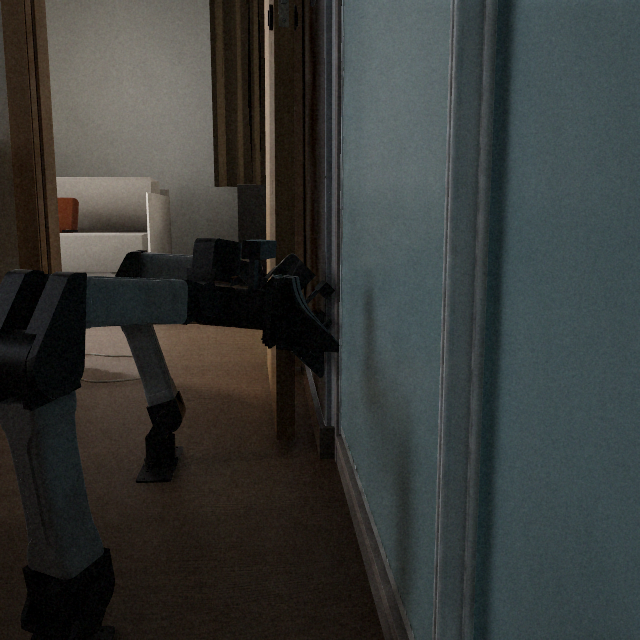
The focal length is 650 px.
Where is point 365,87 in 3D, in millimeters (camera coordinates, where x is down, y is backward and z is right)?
(-345, -962, 67)

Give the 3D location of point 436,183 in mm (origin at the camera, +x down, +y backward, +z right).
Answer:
(-117, -555, 100)

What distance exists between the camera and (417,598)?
25.23 inches

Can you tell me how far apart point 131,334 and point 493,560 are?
946 millimetres

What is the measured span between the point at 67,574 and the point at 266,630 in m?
0.271

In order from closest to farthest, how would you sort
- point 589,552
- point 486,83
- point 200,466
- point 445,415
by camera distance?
point 589,552
point 486,83
point 445,415
point 200,466

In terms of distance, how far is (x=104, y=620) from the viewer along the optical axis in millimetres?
835

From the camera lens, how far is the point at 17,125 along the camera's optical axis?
204.9cm

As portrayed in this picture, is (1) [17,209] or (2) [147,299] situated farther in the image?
(1) [17,209]

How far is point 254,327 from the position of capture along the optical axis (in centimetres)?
90.7

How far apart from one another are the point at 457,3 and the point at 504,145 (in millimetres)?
110

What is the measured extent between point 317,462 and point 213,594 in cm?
51.5

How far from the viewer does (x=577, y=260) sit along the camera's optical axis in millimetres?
384

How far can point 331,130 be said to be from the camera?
1.318m

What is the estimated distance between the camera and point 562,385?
0.406 metres

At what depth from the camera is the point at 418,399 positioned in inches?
24.78

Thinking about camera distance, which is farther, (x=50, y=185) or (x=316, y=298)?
(x=50, y=185)
